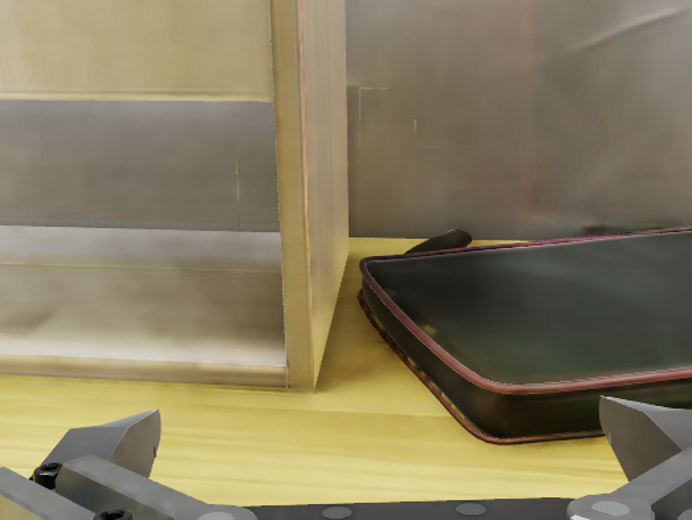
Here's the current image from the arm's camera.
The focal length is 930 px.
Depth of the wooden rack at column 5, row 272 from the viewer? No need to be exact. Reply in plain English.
The wooden rack at column 5, row 272 sits about 22in away.
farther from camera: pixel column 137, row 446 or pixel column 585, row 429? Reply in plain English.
Pixel column 585, row 429 is further away.
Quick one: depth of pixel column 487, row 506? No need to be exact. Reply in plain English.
Roughly 6in from the viewpoint.
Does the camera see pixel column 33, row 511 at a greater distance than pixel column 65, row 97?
no
